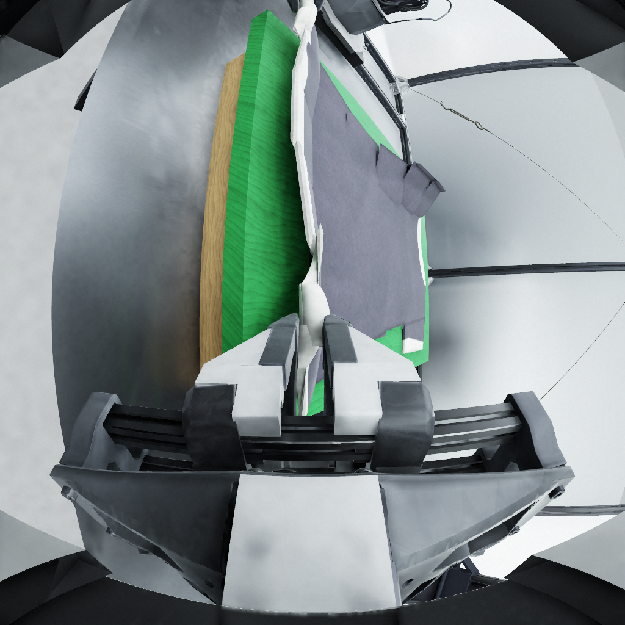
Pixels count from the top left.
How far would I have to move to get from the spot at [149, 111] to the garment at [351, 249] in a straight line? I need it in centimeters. About 22.0cm apart.
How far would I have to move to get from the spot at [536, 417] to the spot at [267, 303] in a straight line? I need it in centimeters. About 16.7cm apart.
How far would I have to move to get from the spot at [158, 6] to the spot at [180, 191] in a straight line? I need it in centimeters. About 19.9cm apart.
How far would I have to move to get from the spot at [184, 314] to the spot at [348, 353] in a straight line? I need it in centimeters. About 17.2cm apart.
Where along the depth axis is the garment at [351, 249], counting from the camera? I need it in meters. 0.302m or so.
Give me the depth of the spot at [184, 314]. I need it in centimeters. 23.1cm from the camera.
